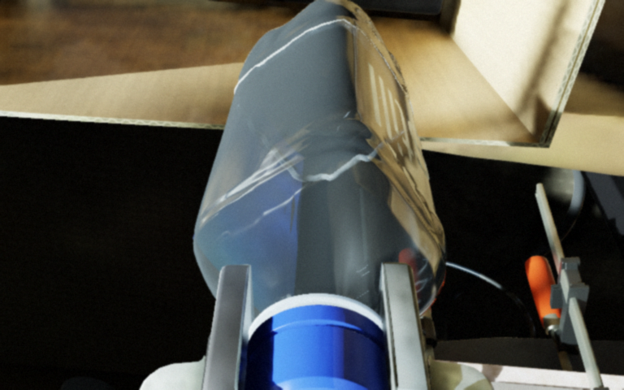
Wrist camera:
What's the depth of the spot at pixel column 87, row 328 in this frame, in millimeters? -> about 1680 millimeters
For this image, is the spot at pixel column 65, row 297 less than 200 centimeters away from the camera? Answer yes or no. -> yes
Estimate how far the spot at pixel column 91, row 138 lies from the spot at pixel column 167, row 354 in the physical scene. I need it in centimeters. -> about 73.1 centimeters
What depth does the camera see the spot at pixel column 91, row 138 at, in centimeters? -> about 127.4 centimeters
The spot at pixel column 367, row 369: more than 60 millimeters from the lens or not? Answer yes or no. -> yes
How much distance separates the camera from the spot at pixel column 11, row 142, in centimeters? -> about 129.5 centimeters
